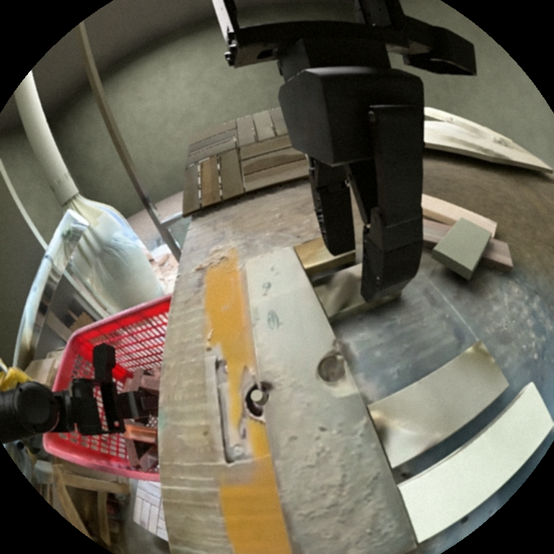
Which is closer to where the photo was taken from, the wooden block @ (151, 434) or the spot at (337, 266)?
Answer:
The spot at (337, 266).
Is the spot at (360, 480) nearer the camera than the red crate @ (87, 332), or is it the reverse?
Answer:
The spot at (360, 480).
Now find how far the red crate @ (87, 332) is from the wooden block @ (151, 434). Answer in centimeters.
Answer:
Approximately 37.9 cm.
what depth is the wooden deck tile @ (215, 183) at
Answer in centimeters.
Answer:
Approximately 45.4 cm.
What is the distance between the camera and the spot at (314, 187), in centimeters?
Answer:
Approximately 16.9 cm.
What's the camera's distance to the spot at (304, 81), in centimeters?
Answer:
Approximately 6.9 cm.
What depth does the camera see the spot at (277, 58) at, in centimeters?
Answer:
Approximately 8.5 cm.
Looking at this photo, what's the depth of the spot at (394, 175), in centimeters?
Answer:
Approximately 7.6 cm.
